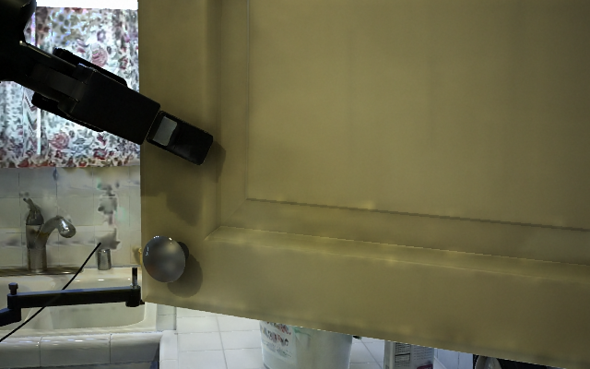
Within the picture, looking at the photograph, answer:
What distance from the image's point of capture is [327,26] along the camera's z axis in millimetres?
408

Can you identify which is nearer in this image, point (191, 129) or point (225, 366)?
point (191, 129)

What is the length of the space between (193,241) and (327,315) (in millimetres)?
104

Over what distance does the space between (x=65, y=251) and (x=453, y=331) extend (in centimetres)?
200.1

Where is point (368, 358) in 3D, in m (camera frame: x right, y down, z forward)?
(0.166, 0.395, 1.564)

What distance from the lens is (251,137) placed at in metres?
0.437

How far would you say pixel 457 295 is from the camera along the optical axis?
0.405 m

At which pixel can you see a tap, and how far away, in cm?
(32, 219), 211.7 cm

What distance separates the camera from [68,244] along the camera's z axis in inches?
87.48

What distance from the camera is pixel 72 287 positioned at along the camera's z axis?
2.099 metres

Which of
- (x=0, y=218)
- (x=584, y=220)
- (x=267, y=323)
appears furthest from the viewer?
(x=0, y=218)

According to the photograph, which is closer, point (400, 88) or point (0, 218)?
point (400, 88)

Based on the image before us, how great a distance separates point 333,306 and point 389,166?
3.82 inches

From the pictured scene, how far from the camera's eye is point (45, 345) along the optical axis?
1.616 m

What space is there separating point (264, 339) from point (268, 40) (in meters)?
1.139

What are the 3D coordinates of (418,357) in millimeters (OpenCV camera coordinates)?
(244, 340, 1356)

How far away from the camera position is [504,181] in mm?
385

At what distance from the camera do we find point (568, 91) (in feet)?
1.203
